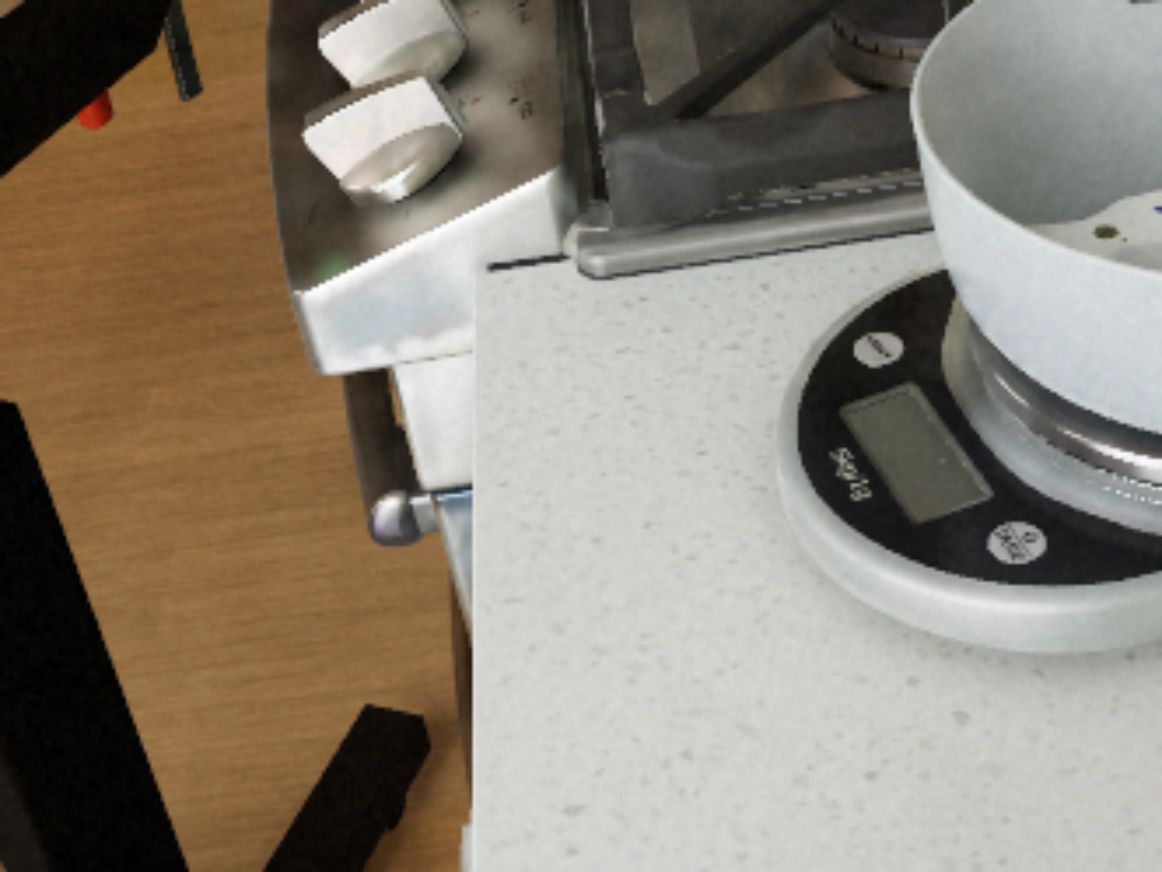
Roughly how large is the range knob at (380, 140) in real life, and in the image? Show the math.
Real size ≈ 5.1 cm
Endpoints: (332, 173), (450, 94)
Apparent size = √((450 - 332)² + (173 - 94)²) = 142 px
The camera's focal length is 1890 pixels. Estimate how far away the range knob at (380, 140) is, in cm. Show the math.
Depth = focal length · real size / apparent size = 1890 · 5.1 / 142 = 67.9 cm
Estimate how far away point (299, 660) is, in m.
1.74
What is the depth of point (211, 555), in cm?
186.2
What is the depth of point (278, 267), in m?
2.27
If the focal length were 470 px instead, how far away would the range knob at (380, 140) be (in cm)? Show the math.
Depth = focal length · real size / apparent size = 470 · 5.1 / 142 = 16.9 cm
